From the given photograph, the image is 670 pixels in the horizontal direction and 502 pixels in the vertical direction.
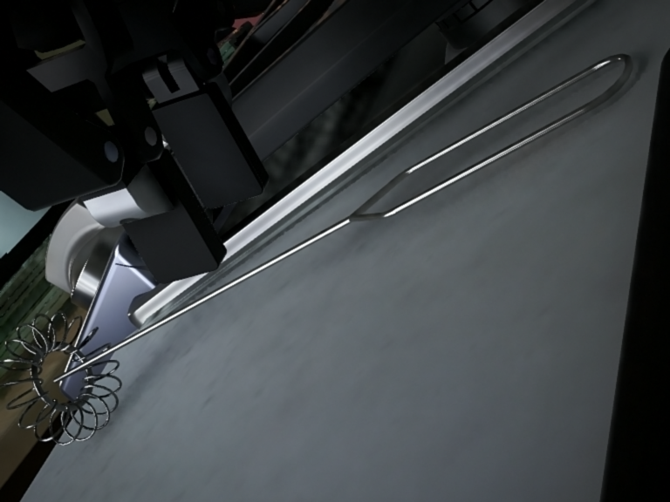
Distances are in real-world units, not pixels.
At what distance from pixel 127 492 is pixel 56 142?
0.384ft

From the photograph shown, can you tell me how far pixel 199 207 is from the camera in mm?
317

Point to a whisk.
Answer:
[495, 156]

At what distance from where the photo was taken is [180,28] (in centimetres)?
32.3

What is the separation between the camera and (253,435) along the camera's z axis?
0.295m

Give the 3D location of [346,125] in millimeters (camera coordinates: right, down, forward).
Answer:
(6, -64, 603)

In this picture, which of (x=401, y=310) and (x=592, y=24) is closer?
(x=401, y=310)

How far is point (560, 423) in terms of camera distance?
192 mm

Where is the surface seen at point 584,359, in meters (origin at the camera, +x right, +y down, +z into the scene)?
(0.042, 0.019, 0.201)

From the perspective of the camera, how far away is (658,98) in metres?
0.165

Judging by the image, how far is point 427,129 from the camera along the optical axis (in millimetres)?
379

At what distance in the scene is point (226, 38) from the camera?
1.014 metres

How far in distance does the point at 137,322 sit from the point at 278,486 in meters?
0.231

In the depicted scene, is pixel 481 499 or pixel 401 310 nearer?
pixel 481 499

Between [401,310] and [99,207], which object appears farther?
[99,207]

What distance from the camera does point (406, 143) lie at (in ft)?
1.269

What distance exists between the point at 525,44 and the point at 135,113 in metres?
0.125

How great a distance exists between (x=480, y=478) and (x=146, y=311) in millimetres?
293
